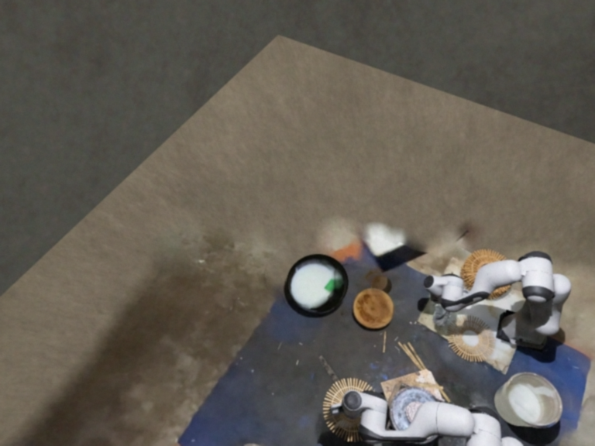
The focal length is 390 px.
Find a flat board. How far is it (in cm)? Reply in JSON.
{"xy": [392, 386], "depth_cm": 192.4}
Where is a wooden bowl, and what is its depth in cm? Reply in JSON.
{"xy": [377, 310], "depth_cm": 222.7}
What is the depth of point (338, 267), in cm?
237.3
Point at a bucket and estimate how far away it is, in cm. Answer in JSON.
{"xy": [512, 401], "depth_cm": 195.6}
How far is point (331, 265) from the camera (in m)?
2.414
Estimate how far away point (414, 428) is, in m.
1.414
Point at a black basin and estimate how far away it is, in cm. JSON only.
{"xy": [315, 282], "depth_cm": 237.3}
